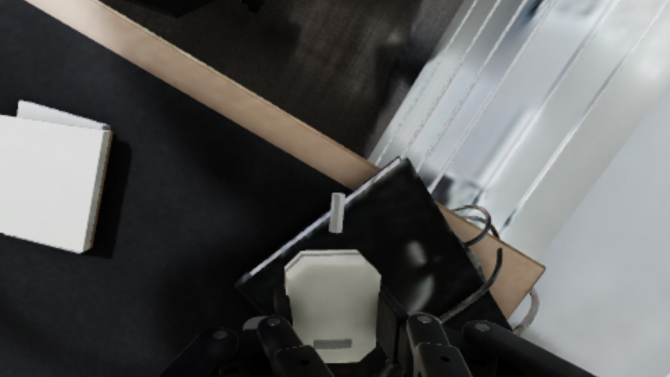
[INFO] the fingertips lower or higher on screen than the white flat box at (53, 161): lower
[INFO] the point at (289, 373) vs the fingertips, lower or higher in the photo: lower
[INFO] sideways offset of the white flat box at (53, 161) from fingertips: left: 16 centimeters
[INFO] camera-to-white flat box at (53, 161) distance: 21 centimeters
